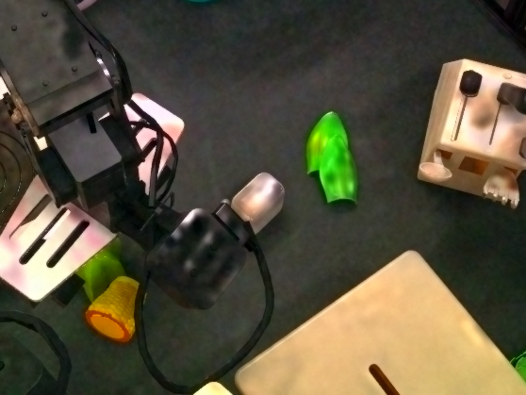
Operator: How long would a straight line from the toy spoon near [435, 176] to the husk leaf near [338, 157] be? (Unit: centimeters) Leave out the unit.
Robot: 10.9
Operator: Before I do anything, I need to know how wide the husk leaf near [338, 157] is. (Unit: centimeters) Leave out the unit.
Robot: 3.2
